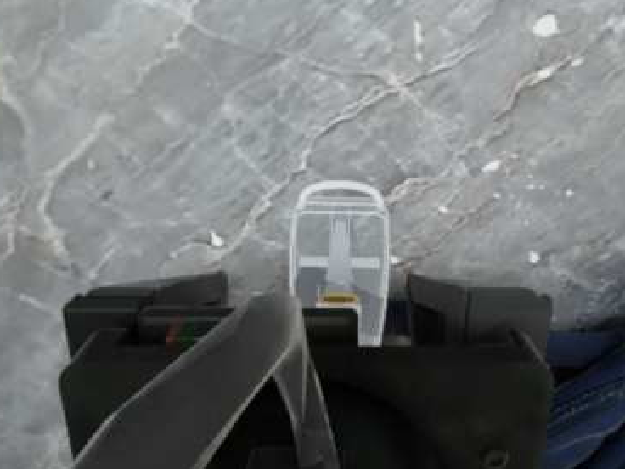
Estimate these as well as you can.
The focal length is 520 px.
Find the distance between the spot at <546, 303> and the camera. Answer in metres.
It's 0.131 m away.

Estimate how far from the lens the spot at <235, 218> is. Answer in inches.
Close to 9.1 in.

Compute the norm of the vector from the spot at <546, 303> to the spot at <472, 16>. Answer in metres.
They're about 0.110 m apart.

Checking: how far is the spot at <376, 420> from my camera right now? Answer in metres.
Close to 0.101 m.

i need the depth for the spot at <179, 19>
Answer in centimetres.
Its depth is about 19.2 cm.

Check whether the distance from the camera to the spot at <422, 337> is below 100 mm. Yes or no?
No

